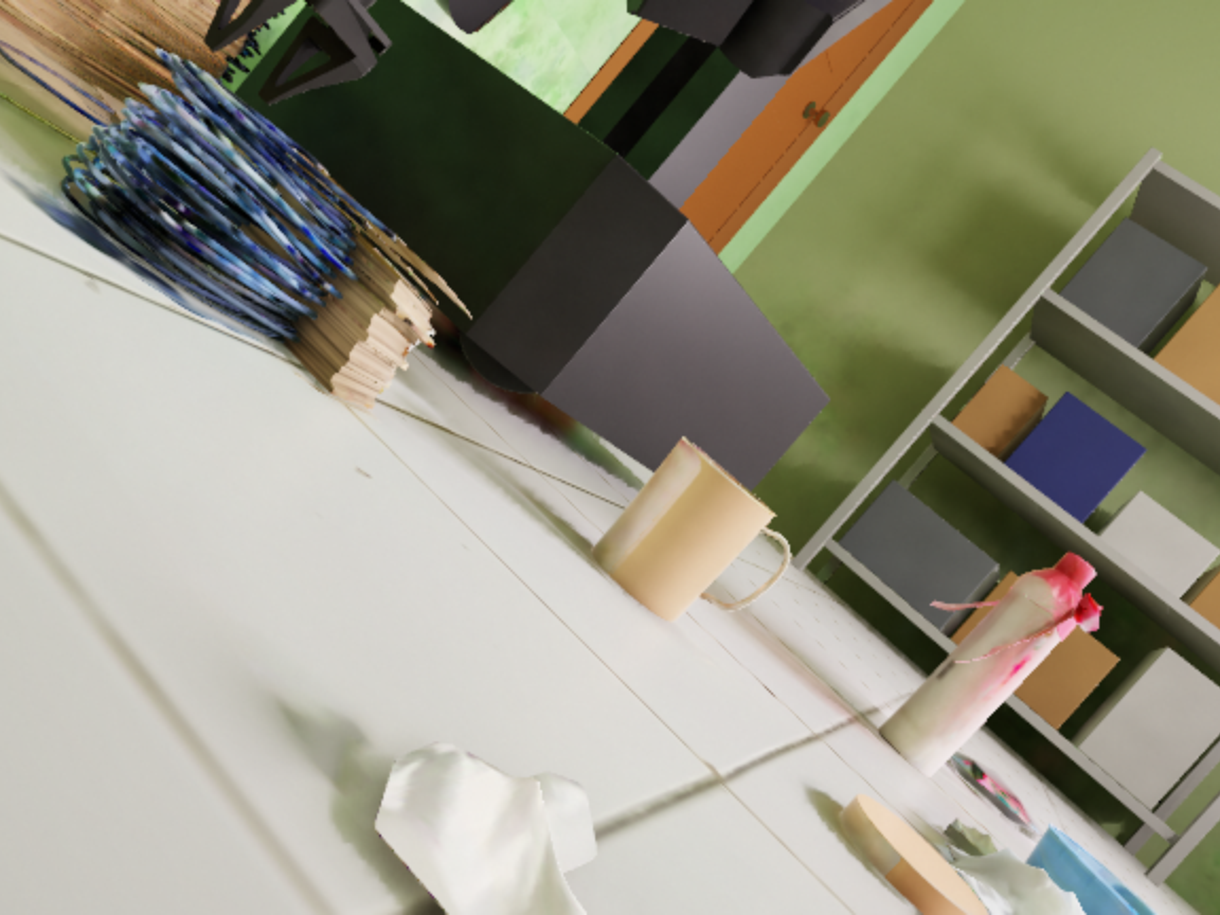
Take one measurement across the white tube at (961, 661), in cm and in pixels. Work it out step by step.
Physical span ≈ 25.1 cm
Endpoints: (880, 734), (1079, 558)
Span in pixels = √((1079 − 880)² + (734 − 558)²) = 266 px
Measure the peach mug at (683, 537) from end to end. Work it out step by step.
Physical span ≈ 10.7 cm
Endpoints: (635, 497), (757, 599)
Span in pixels = √((757 − 635)² + (599 − 497)²) = 159 px
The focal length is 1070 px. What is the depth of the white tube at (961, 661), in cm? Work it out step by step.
Depth = focal length × physical span ÷ span in pixels = 1070 × 25.1 ÷ 266 = 101.0 cm
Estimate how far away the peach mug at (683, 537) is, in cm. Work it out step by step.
Depth = focal length × physical span ÷ span in pixels = 1070 × 10.7 ÷ 159 = 72.0 cm
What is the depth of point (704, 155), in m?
1.29
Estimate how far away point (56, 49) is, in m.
0.85
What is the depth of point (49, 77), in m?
0.73
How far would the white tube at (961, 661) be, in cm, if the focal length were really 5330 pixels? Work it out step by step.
Depth = focal length × physical span ÷ span in pixels = 5330 × 25.1 ÷ 266 = 502.9 cm
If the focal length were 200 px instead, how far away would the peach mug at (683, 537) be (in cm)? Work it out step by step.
Depth = focal length × physical span ÷ span in pixels = 200 × 10.7 ÷ 159 = 13.5 cm
